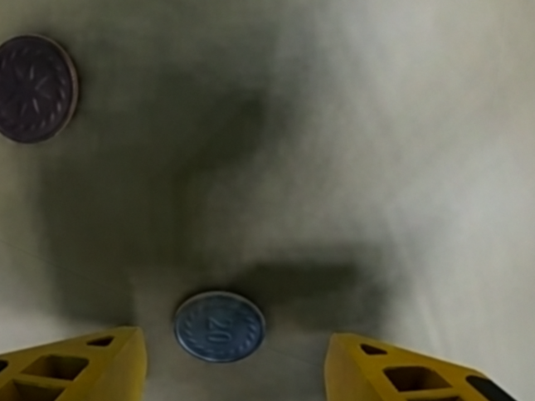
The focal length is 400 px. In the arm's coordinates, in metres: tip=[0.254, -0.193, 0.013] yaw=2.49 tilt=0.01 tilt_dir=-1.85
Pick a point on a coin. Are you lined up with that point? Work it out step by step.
Coin: pixel (222, 320)
Spot straight below the gripper: (235, 328)
Offset right in the picture ~ -0.003 m
Offset up in the picture ~ 0.003 m
Picture right, in the arm's axes = (cos(yaw), sin(yaw)) = (cos(2.49), sin(2.49)) = (-0.795, 0.606)
Picture up, in the arm's axes = (-sin(yaw), cos(yaw)) = (-0.606, -0.795)
Move = offset right * picture right + offset up * picture up = -0.003 * (-0.795, 0.606) + 0.003 * (-0.606, -0.795) = (0.001, -0.004) m
Goal = tip + move = (0.254, -0.193) + (0.001, -0.004) = (0.255, -0.197) m
Length of the move = sqrt(0.001**2 + (-0.004)**2) = 0.004 m
Lined up (within 0.02 m)? 0.004 < 0.02, so yes
